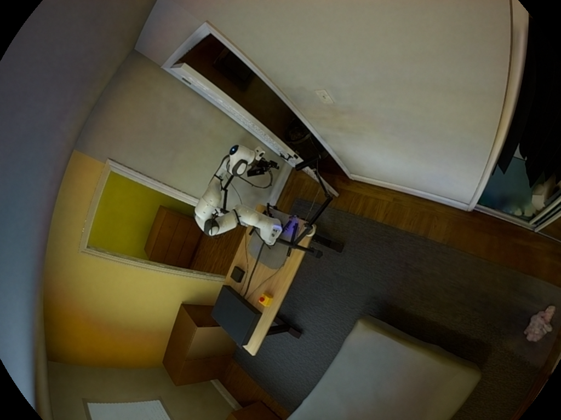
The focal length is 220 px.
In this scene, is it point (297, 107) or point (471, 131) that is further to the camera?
point (297, 107)

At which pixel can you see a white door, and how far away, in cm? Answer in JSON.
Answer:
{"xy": [242, 113], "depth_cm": 131.0}

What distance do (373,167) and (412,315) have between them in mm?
1413

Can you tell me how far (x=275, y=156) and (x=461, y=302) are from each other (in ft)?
8.63

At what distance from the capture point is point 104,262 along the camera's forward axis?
1556 millimetres

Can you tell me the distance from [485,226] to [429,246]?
61.0cm

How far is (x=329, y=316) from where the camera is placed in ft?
6.66

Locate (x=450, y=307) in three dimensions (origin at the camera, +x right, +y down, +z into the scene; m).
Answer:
(1.481, 0.851, 1.365)

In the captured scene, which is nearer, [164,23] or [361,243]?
[164,23]

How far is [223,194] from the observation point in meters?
2.37

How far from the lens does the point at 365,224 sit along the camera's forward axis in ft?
7.03

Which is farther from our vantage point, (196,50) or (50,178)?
(196,50)

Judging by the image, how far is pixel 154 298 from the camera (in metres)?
2.03

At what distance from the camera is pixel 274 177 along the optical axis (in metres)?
2.84

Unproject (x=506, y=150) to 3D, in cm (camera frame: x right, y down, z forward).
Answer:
(143.1, -38.0, 81.3)

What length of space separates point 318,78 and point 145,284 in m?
2.40

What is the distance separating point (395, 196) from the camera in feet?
6.68

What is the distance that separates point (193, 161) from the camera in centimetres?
200.1
